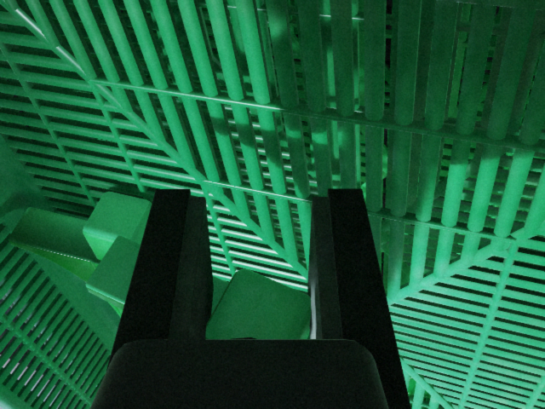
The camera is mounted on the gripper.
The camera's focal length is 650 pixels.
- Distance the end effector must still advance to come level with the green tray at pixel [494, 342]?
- roughly 3.5cm
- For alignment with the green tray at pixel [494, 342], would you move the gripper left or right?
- right
